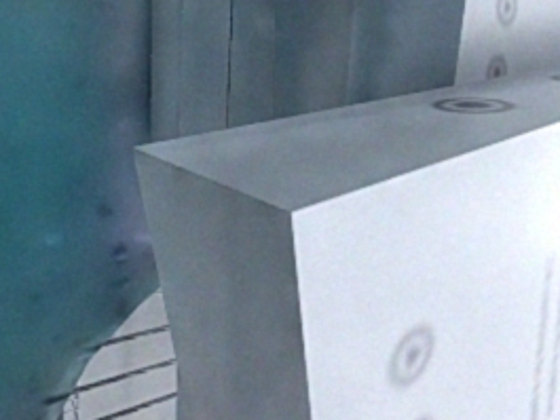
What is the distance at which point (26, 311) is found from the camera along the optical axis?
0.242 metres

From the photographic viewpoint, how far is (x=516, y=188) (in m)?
0.058

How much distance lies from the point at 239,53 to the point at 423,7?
73 millimetres

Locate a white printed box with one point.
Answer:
(516, 226)

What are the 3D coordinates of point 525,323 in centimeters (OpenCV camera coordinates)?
(3.5, 1.6, 6.8)

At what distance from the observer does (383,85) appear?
106 millimetres

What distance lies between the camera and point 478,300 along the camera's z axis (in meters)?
0.059

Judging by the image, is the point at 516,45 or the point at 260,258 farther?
the point at 516,45

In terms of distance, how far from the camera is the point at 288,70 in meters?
0.133

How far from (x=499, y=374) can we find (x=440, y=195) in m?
0.032

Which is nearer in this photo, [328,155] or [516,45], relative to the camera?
[328,155]

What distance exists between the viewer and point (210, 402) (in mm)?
67

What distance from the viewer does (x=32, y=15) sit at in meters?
0.218

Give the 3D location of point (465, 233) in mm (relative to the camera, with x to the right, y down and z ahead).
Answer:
(21, 3, 54)

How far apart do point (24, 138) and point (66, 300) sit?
0.223 ft

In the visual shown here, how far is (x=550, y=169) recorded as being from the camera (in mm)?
62

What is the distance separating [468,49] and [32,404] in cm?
23.4

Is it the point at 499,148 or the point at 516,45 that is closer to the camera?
the point at 499,148
